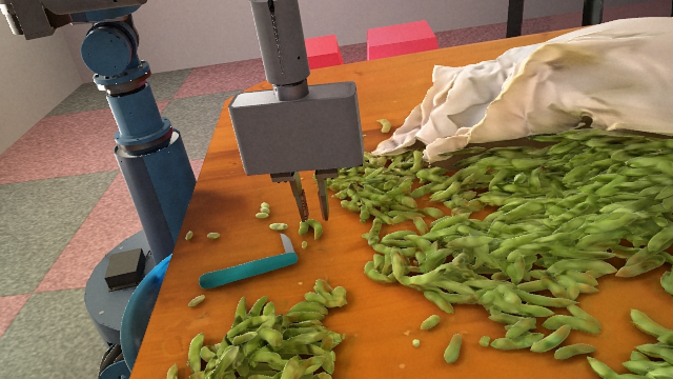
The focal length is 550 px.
what is distance between the spot at (597, 242) and the spot at (257, 99)
[inches]
About 15.4 inches
How far is the spot at (494, 340) from where the picture was taken (inches)?
About 20.3 inches
Not the pixel distance, the real one: how far is the spot at (647, 218) from the spot at (494, 340) (inches)?
About 8.6 inches
Give me the depth of the spot at (623, 96). [inches]
About 25.2 inches
what is distance of the spot at (647, 218) to the camera
[inches]
About 22.7 inches
Tell me if the spot at (579, 220) is beyond 44 inches from the camera. True or false?
False
Tell me the distance from the viewpoint to the spot at (597, 242). [inches]
About 22.6 inches
Let me check the distance from the spot at (579, 220) to the spot at (527, 66). [inches]
About 7.7 inches
